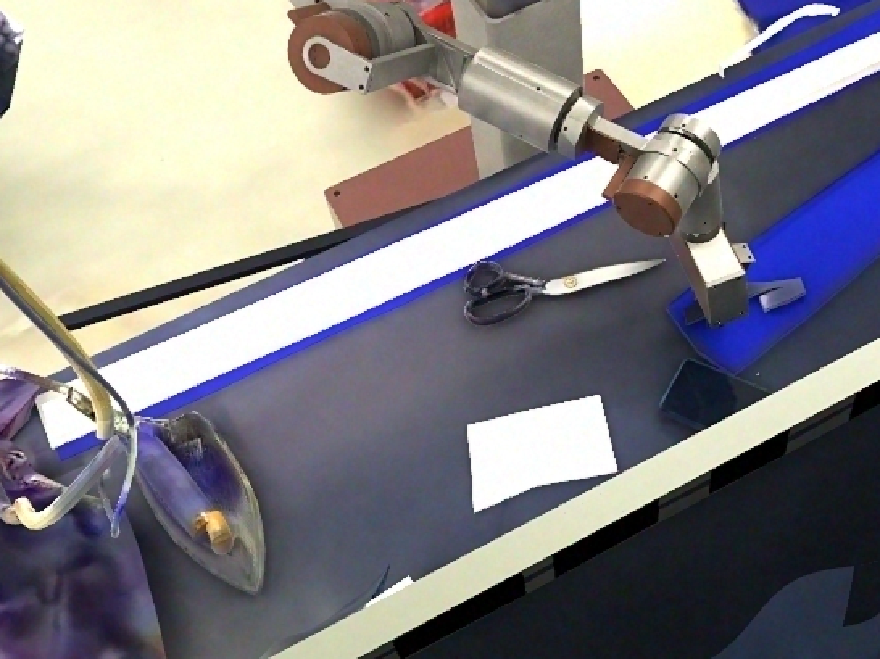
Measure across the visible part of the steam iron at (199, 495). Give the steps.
Real size ≈ 22.2 cm
Opposite edges: (154, 419), (259, 594)
Size in the image = √((259 - 154)² + (594 - 419)²) = 204 px
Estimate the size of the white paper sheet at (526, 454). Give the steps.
Real size ≈ 15.8 cm
Opposite edges: (471, 468), (608, 434)
Size in the image = √((608 - 471)² + (468 - 434)²) = 141 px
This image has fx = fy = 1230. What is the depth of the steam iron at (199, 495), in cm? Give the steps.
Depth = focal length × real size / size in the image = 1230 × 22.2 / 204 = 133.9 cm
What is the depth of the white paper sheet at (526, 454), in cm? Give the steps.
Depth = focal length × real size / size in the image = 1230 × 15.8 / 141 = 137.8 cm
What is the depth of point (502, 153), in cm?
182.7
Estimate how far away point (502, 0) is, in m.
1.595
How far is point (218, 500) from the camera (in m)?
1.311
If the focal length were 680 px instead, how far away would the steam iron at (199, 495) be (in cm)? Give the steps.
Depth = focal length × real size / size in the image = 680 × 22.2 / 204 = 74.0 cm
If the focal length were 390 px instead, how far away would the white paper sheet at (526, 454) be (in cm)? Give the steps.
Depth = focal length × real size / size in the image = 390 × 15.8 / 141 = 43.7 cm
